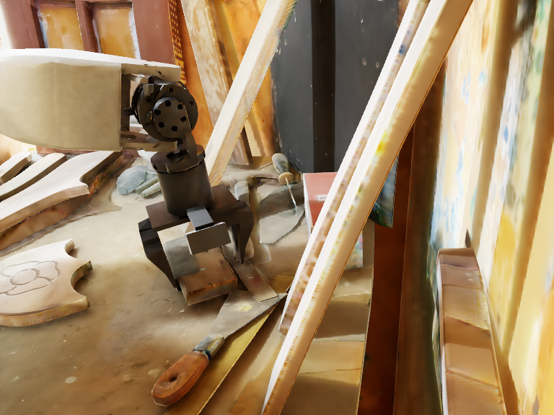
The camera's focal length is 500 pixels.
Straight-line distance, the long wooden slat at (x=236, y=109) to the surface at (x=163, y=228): 25.1 cm.
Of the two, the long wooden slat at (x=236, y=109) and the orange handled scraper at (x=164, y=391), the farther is the long wooden slat.
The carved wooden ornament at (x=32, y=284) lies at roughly 67.0 cm from the camera.
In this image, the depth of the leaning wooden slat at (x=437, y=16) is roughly 26.6 cm.
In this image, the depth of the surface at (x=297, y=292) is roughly 50.0 cm.
